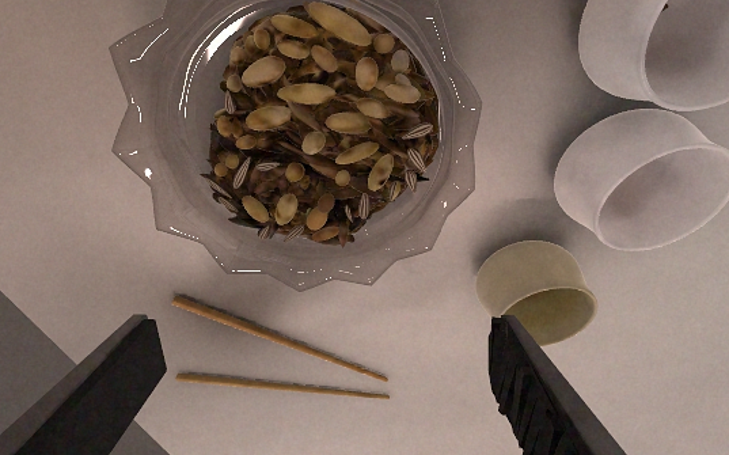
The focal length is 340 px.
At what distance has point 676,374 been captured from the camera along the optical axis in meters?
0.414

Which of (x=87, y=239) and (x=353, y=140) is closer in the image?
(x=353, y=140)

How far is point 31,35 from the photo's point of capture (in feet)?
0.562

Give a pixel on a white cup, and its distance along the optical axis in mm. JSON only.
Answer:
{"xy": [655, 188], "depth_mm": 226}

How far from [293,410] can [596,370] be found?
1.197ft

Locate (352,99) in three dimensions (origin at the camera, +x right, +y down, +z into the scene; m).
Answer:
(-0.006, -0.065, 0.169)

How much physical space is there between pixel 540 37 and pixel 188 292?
31.8cm

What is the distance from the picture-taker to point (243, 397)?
0.417 meters

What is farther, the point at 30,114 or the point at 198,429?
the point at 198,429

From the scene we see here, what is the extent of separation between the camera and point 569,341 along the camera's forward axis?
14.34 inches

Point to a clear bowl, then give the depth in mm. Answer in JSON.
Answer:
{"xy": [188, 53], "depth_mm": 169}

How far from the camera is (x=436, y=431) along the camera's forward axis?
494 mm

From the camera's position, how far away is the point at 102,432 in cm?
7.8

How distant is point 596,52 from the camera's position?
159 millimetres

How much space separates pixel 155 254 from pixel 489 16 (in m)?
0.282

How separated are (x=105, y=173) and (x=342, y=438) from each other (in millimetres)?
458

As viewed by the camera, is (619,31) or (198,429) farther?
(198,429)

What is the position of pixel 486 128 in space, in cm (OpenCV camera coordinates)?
(7.7, -6.3, 21.4)

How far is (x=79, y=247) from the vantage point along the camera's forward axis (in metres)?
0.262
